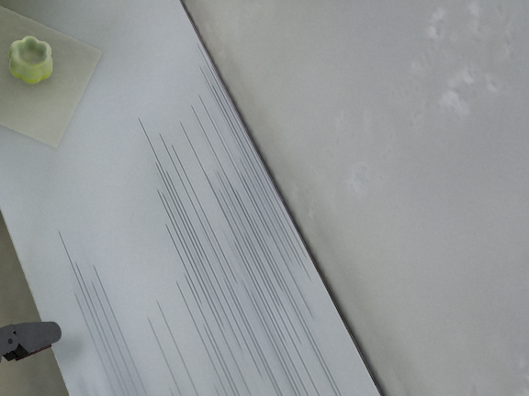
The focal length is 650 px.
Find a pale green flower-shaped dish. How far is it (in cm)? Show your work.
Location: (32, 60)
Opposite edges: (30, 35), (30, 83)
Size in the image = 83 - 35 = 48 px
Real size ≈ 5.7 cm
Depth = focal length * real size / size in the image = 650 * 5.7 / 48 = 77.2 cm
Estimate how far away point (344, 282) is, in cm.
81.4
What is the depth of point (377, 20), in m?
0.65
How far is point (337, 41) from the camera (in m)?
0.70
